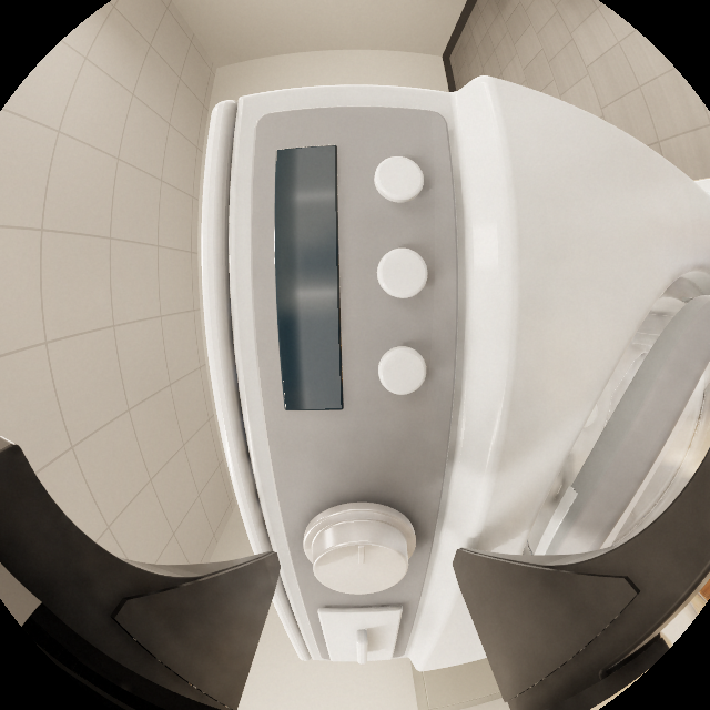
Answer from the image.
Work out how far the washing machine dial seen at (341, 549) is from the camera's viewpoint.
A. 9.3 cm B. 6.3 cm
A
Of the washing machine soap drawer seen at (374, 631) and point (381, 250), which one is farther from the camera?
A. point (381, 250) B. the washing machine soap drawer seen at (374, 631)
B
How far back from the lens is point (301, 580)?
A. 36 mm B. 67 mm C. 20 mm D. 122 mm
D
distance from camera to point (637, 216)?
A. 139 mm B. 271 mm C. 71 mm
C
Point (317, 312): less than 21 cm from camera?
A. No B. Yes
B
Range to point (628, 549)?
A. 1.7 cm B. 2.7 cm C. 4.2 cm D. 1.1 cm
B
